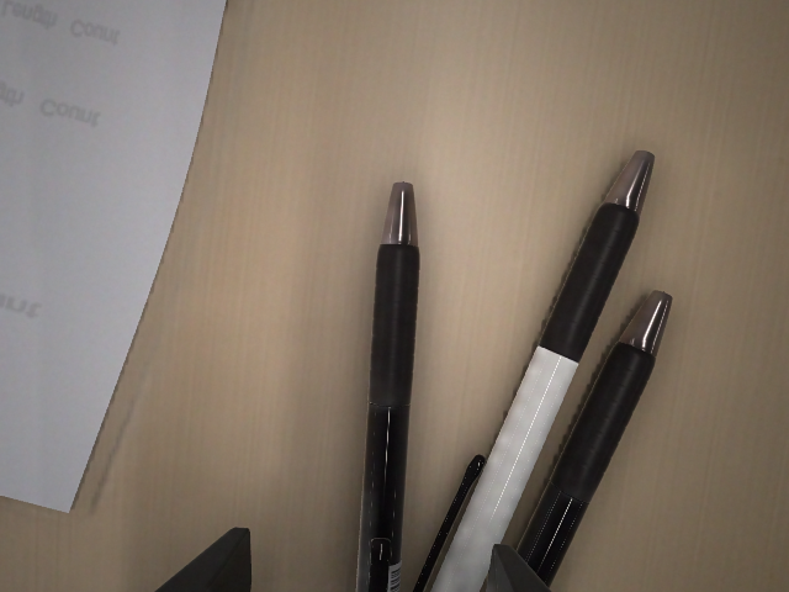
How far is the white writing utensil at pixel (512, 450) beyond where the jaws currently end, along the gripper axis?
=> around 3.8 centimeters
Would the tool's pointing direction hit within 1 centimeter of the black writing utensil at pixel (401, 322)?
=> nope
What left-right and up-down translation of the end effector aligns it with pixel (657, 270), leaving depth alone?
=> right: 7.0 centimeters; up: 3.4 centimeters
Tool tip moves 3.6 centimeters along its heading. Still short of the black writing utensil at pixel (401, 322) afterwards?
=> yep
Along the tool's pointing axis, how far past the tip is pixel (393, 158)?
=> around 7.2 centimeters
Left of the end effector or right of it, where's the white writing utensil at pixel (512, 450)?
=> right
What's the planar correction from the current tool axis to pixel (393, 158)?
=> right: 0.3 centimeters; up: 6.2 centimeters
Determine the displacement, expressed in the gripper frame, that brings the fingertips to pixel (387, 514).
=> right: 0.2 centimeters; down: 1.7 centimeters; forward: 3.2 centimeters
